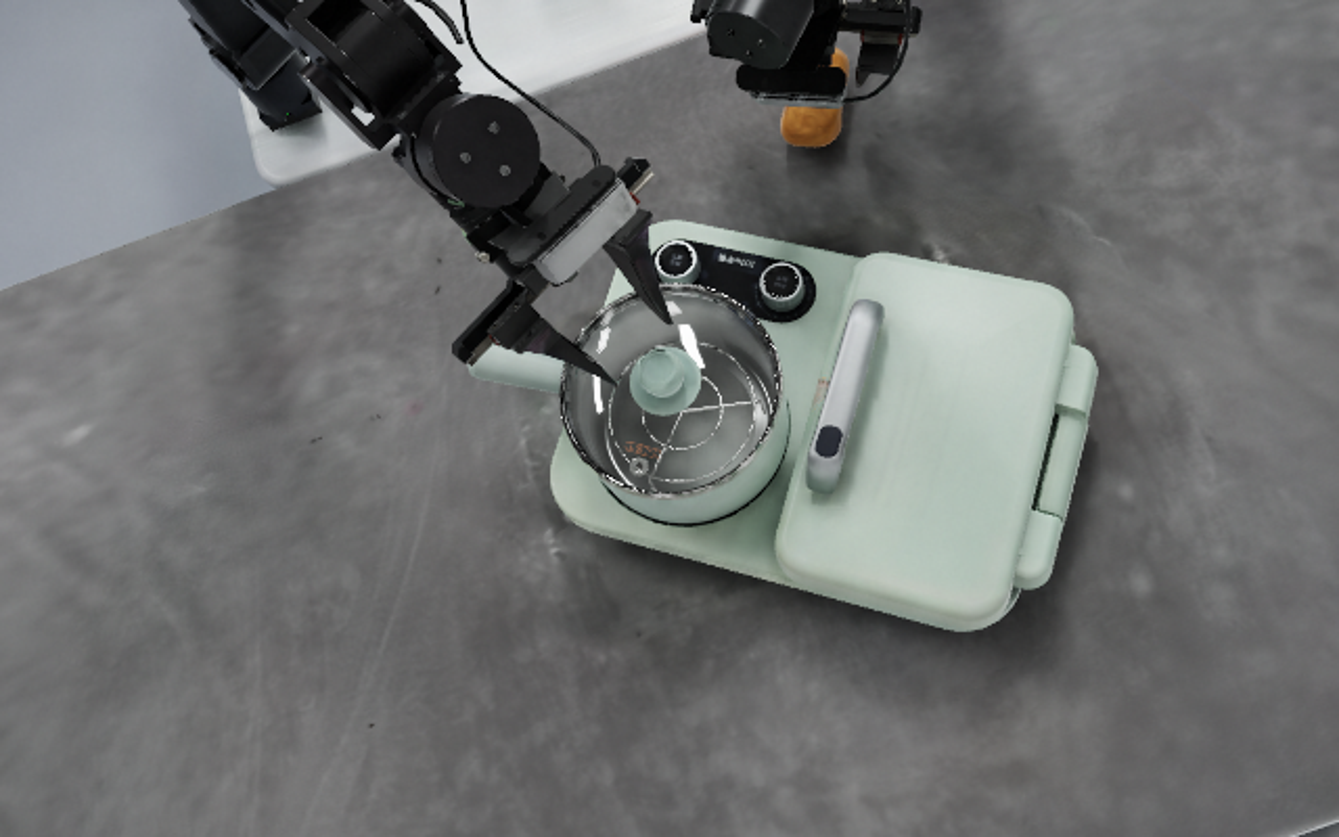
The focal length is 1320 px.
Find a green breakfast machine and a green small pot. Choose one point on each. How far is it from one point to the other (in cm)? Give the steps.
Green breakfast machine: at (871, 469), depth ≈ 93.6 cm
Green small pot: at (733, 494), depth ≈ 93.7 cm
Offset across the image ≈ 9.9 cm
Depth offset = 93.7 − 93.6 = 0.1 cm
Straight-line distance = √(offset across the image² + depth offset²) = √(9.9² + 0.1²) = 9.9 cm
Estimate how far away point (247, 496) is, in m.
1.105
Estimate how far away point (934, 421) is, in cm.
94.0
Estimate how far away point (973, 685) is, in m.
0.968
